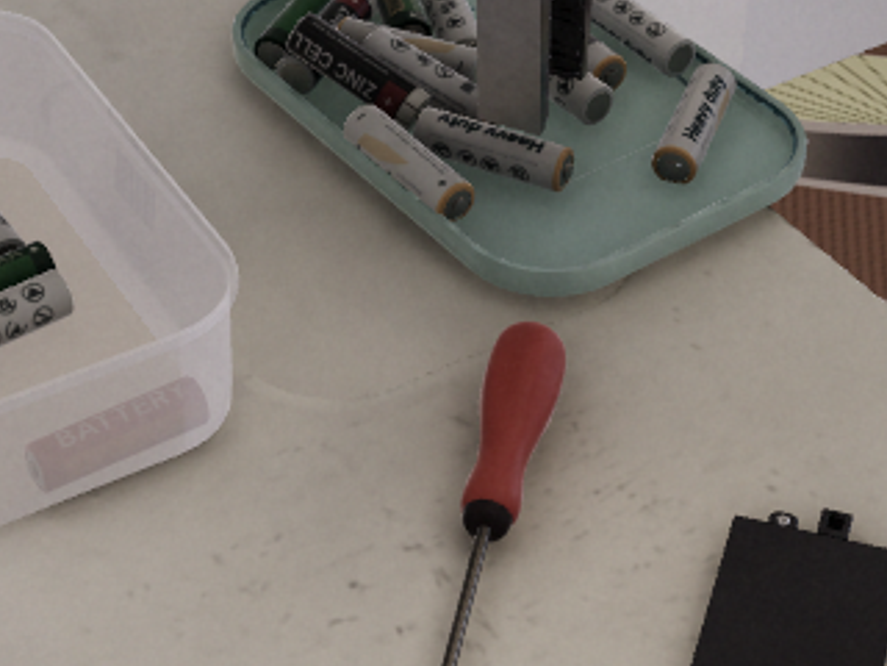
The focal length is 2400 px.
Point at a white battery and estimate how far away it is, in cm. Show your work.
Location: (483, 151)
Edge pixels: (416, 127), (573, 172)
Size in the image = √((573 - 416)² + (172 - 127)²) = 163 px
Actual size ≈ 5.1 cm
Depth = focal length · actual size / size in the image = 2400 · 5.1 / 163 = 75.1 cm
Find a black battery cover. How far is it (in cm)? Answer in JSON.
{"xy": [821, 659], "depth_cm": 57.6}
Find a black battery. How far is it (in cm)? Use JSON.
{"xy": [320, 54], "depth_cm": 75.1}
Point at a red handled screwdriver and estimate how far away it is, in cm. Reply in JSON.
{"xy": [503, 445], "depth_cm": 62.2}
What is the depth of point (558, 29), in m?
0.71
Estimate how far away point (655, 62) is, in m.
0.77
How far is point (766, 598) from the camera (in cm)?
59.1
